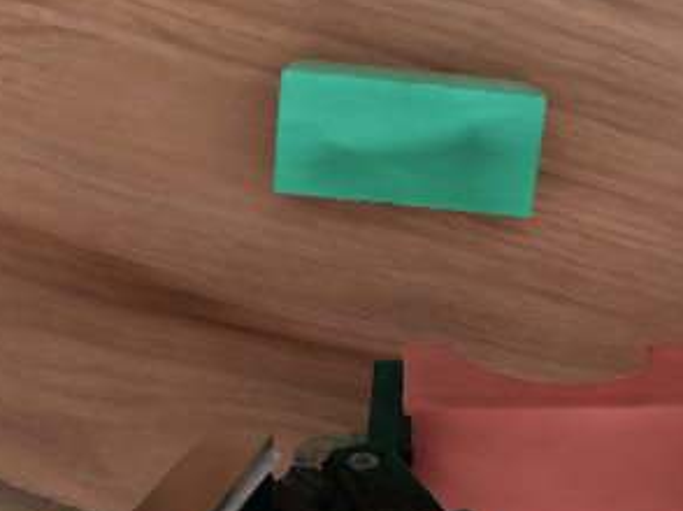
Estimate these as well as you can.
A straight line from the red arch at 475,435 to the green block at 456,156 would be 2.8 in long.
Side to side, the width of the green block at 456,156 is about 1.3 in.
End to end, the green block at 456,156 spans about 2.3 in.
